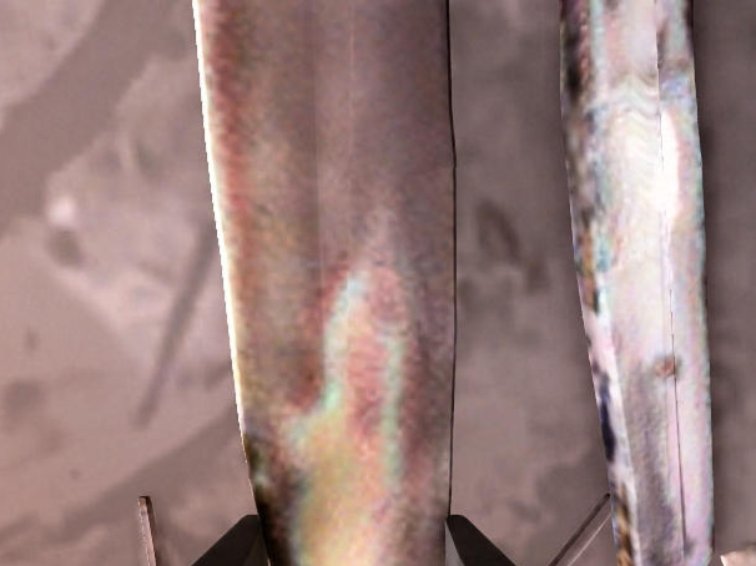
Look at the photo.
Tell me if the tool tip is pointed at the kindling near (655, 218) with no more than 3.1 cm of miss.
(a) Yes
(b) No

(b)

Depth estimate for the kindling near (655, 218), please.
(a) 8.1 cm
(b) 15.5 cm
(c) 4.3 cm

(b)

